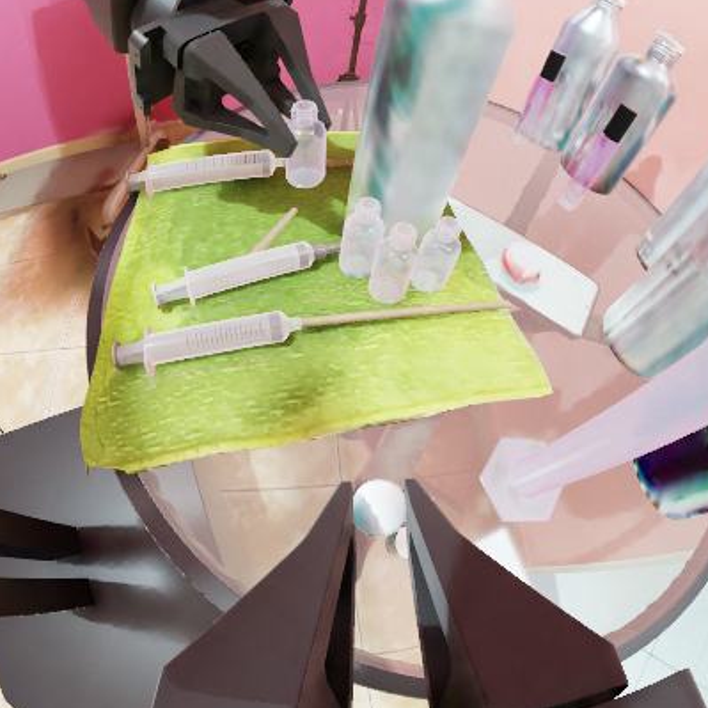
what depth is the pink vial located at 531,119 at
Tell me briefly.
The pink vial located at 531,119 appears at a camera distance of 344 millimeters.
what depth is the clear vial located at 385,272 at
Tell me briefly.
The clear vial located at 385,272 appears at a camera distance of 209 millimeters.
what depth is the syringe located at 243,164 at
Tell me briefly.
The syringe located at 243,164 appears at a camera distance of 264 millimeters.
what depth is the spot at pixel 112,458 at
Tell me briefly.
The spot at pixel 112,458 appears at a camera distance of 169 millimeters.
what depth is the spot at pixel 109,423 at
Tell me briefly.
The spot at pixel 109,423 appears at a camera distance of 178 millimeters.
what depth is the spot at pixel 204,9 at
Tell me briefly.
The spot at pixel 204,9 appears at a camera distance of 137 millimeters.
